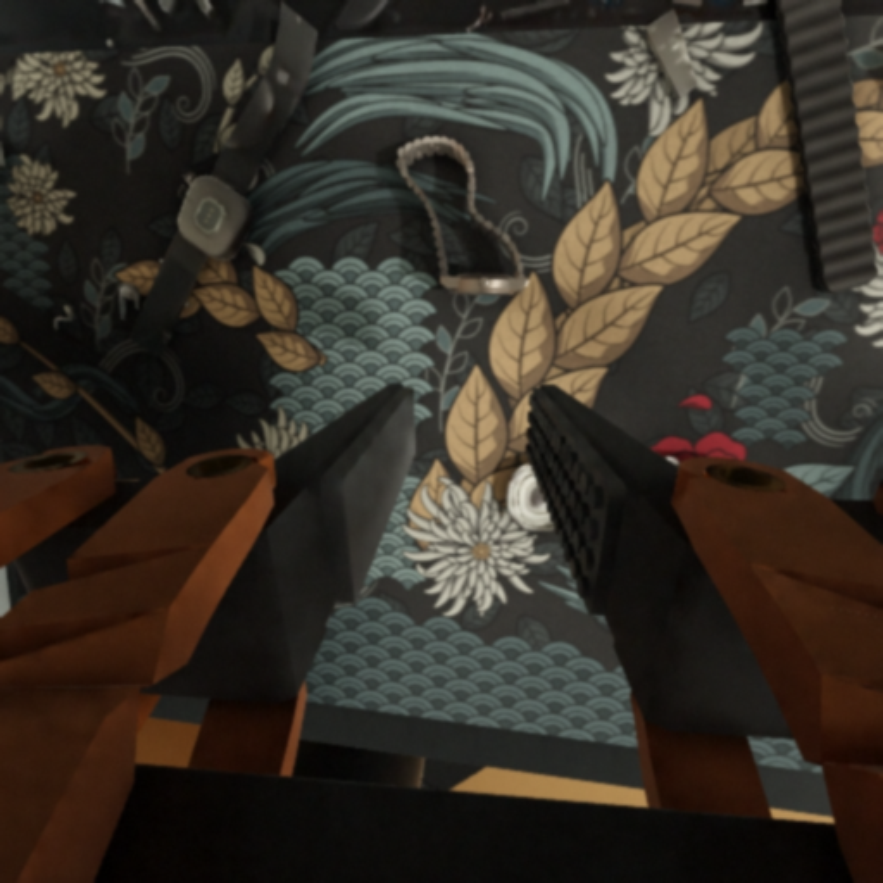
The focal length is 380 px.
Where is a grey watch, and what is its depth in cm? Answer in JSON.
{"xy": [202, 233], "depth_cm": 18.5}
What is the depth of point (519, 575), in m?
0.200
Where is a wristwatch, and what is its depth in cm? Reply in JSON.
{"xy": [438, 144], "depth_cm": 16.4}
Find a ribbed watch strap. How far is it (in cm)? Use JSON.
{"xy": [835, 162], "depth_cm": 15.7}
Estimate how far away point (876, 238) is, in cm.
16.2
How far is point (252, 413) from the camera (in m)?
0.204
